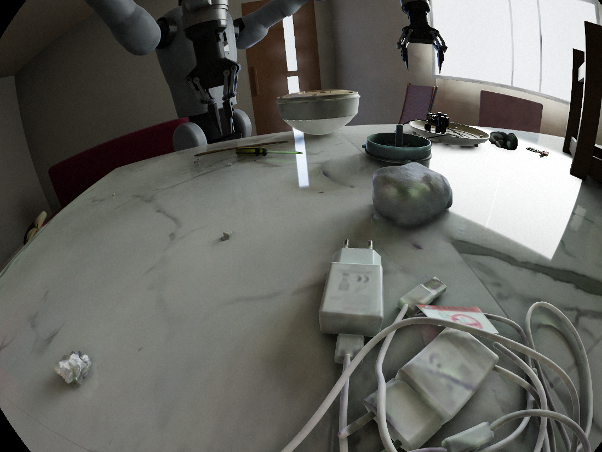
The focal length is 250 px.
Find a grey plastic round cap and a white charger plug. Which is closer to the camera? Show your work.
Grey plastic round cap: pixel (384, 148), depth ≈ 34.1 cm
White charger plug: pixel (349, 304), depth ≈ 12.5 cm
Depths: 12.5 < 34.1
Closer to the camera: white charger plug
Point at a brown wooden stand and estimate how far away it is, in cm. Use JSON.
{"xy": [581, 142], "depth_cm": 26.7}
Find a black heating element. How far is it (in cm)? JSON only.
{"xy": [443, 121], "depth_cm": 46.0}
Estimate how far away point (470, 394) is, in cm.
7.3
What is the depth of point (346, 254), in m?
0.165
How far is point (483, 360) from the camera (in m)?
0.084
